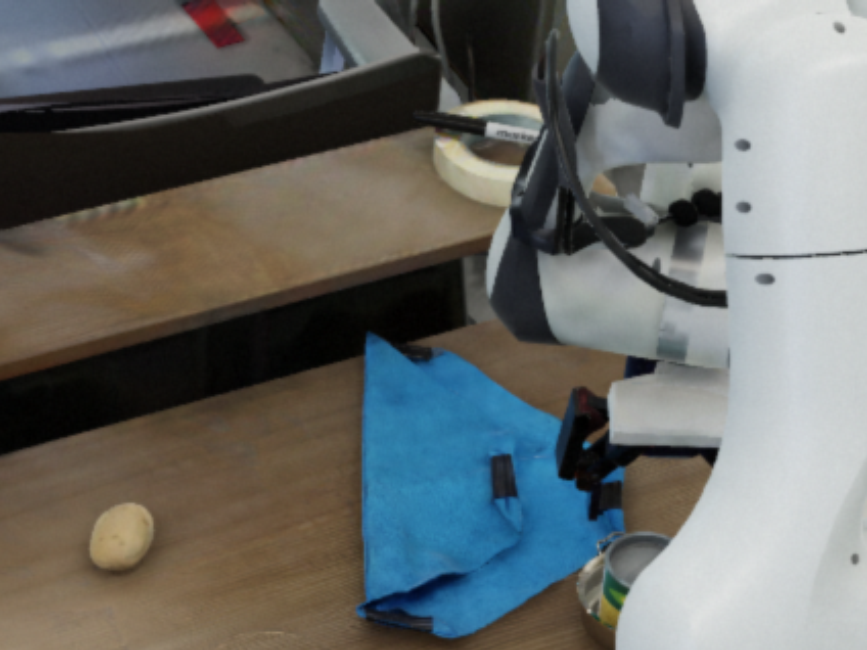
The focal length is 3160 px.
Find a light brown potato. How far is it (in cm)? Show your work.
Position in the image: (115, 528)
Endpoints: (92, 536), (152, 536)
Apparent span = 152 - 92 = 60 px
Real span ≈ 4.3 cm
Depth = focal length · real span / apparent span = 3160 · 4.3 / 60 = 226.5 cm
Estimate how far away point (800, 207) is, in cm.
149.9
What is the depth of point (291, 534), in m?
2.313
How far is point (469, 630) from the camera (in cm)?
225.4
